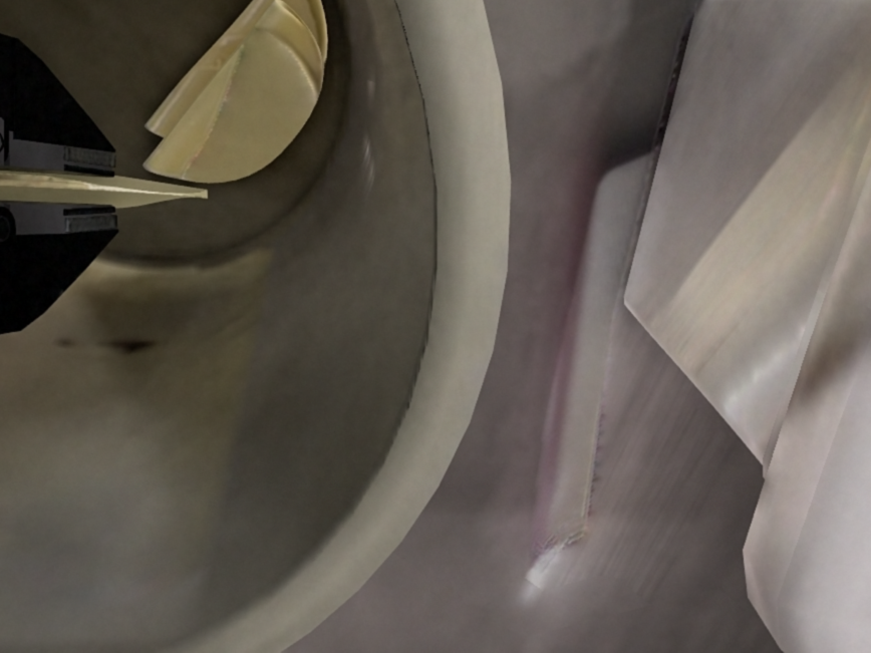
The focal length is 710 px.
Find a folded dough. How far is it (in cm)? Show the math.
Pixel: (254, 115)
Edge pixels: (193, 181), (311, 34)
Span in the image = √((311 - 193)² + (181 - 34)²) = 189 px
Real span ≈ 7.8 cm
Depth = focal length × real span / span in the image = 710 × 7.8 / 189 = 29.3 cm
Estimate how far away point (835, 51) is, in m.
0.20
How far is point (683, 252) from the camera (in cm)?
27.2
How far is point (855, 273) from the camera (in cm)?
14.2
